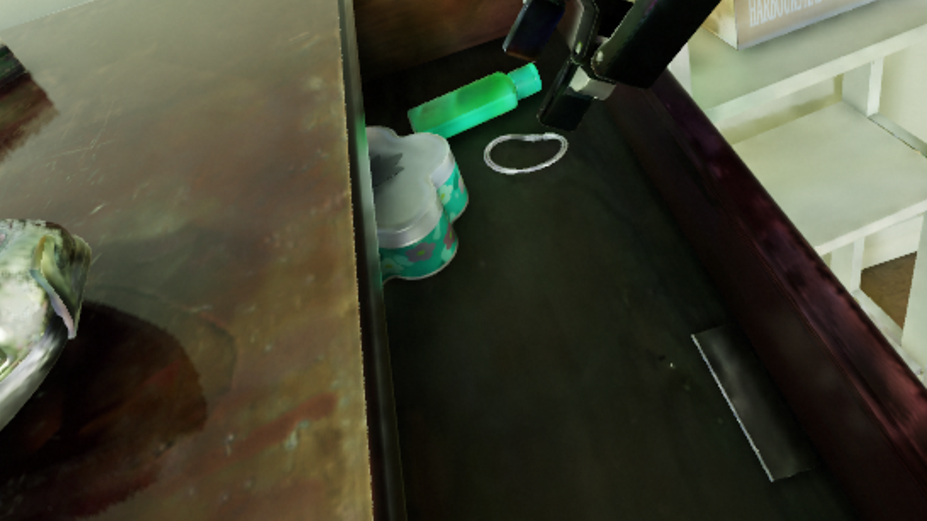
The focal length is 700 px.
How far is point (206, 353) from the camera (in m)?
0.25
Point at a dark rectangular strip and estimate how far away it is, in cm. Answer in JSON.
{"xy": [793, 453], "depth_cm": 29.4}
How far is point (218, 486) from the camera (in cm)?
21.3
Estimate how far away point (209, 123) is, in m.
0.38
